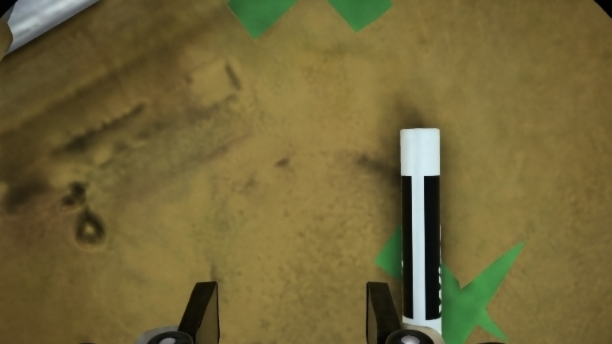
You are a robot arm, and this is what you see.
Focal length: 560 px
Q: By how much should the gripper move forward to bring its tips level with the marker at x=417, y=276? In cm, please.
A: In the pointing direction, the distance still to close between the jaws and the marker is 5.1 centimeters.
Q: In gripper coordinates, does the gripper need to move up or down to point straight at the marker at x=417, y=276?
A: For pointing at the marker at x=417, y=276, the required vertical shift in the end effector's frame is down.
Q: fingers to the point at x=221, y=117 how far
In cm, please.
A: The point at x=221, y=117 is located 10.4 centimeters from the end effector's fingertips.
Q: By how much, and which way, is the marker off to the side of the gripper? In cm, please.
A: The lateral offset of the marker from the gripper fingertips is 5.3 centimeters right.
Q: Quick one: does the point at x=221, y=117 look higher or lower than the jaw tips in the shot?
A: The point at x=221, y=117 is higher in the shot.
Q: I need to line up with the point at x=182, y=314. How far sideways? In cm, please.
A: Taken left-right from the claw, the point at x=182, y=314 is located 5.4 centimeters left.
